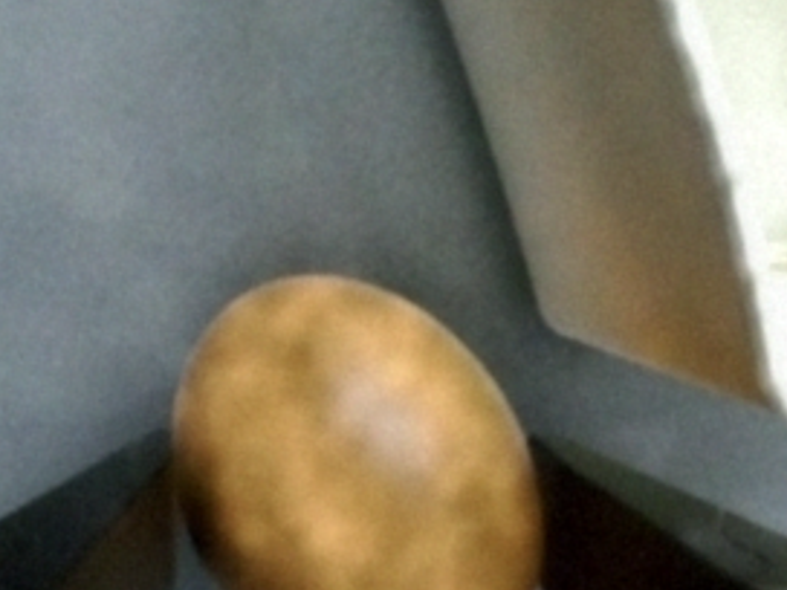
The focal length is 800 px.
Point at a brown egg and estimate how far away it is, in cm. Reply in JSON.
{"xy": [397, 484], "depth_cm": 7.9}
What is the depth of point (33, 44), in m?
0.124
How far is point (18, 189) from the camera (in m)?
0.125
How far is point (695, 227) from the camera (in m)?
0.067
